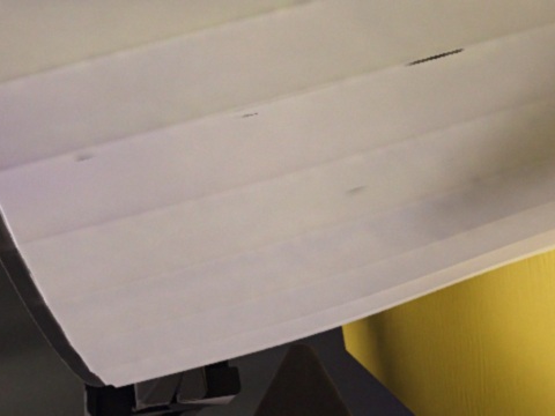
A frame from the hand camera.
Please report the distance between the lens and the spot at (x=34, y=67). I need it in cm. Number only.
10.6
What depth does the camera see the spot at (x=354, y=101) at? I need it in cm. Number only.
11.9
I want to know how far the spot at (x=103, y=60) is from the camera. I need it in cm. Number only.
10.7
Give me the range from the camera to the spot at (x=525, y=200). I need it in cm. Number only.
15.3
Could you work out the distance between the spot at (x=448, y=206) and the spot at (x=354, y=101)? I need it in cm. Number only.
4.5
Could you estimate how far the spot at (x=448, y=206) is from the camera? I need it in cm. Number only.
14.2
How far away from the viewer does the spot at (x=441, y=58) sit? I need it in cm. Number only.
12.2
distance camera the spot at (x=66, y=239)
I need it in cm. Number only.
11.5
